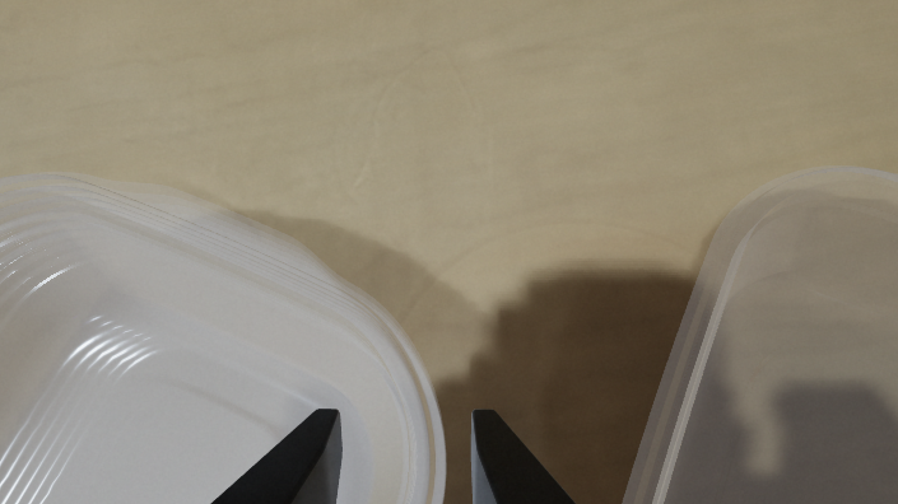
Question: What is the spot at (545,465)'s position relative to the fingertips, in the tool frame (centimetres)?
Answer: Right by 4.2cm, down by 7.2cm, forward by 7.8cm

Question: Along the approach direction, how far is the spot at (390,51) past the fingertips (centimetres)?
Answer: 18.8cm

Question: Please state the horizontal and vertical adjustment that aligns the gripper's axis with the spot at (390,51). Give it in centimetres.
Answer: Left by 1.5cm, up by 5.5cm

